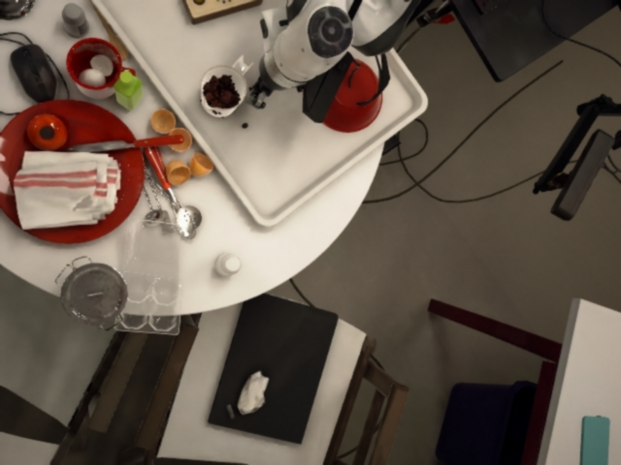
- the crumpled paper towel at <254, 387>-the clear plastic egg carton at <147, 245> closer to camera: The clear plastic egg carton
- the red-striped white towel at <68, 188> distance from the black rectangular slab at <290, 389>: 0.76 m
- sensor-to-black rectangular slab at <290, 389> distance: 1.53 m
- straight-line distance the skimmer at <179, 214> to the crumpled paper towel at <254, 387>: 0.52 m
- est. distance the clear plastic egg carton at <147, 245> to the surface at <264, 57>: 0.40 m
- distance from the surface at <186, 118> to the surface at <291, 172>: 0.23 m
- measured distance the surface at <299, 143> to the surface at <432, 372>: 1.13 m
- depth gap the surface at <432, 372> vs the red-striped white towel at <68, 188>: 1.03 m
